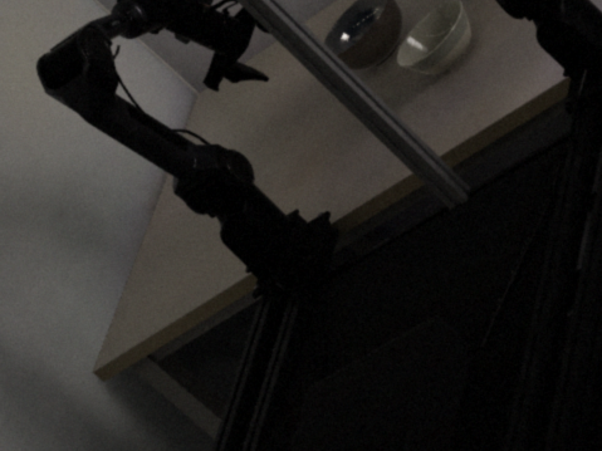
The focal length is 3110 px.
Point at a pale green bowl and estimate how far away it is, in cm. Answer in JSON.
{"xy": [443, 28], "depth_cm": 467.6}
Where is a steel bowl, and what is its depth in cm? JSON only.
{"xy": [370, 18], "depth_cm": 488.8}
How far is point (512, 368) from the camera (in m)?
3.836
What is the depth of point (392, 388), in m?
3.864
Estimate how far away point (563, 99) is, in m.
4.366
